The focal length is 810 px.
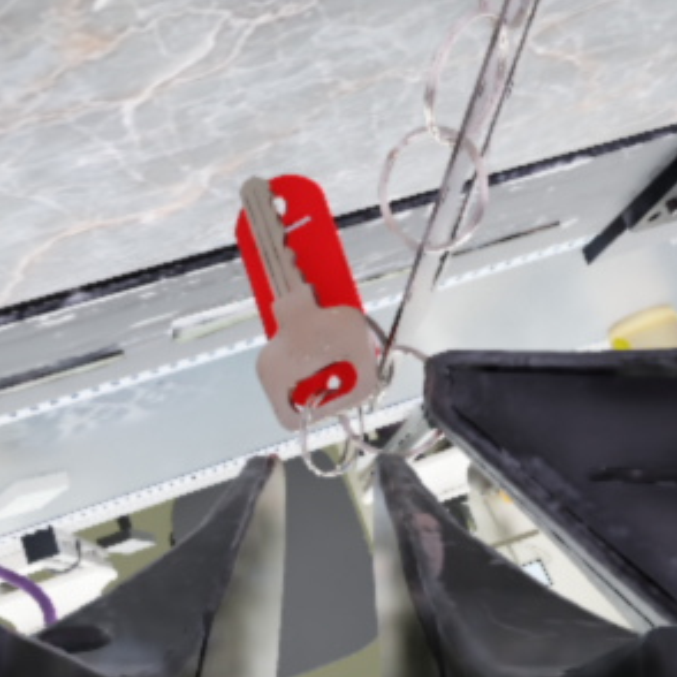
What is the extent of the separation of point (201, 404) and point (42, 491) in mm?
136

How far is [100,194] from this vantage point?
0.861 ft

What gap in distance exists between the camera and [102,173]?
252 millimetres

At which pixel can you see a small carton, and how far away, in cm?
(37, 493), 56.9 cm

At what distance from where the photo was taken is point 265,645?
115 millimetres

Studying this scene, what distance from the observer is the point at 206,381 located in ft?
1.632

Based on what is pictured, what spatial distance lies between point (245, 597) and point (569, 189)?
0.354 metres

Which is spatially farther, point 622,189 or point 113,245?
point 622,189

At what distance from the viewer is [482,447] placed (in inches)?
6.04

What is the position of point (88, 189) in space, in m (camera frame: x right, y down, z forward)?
(-0.078, -0.045, 0.258)

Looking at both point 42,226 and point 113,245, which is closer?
point 42,226

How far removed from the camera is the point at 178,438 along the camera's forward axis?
61.9 cm

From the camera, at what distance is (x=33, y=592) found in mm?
435

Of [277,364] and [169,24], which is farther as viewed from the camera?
[169,24]

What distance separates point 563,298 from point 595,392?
50.3cm

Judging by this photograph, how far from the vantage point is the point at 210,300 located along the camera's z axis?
1.225 feet

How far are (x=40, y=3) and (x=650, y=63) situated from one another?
230mm

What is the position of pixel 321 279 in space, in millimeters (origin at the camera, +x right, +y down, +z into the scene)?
(-4, -11, 161)
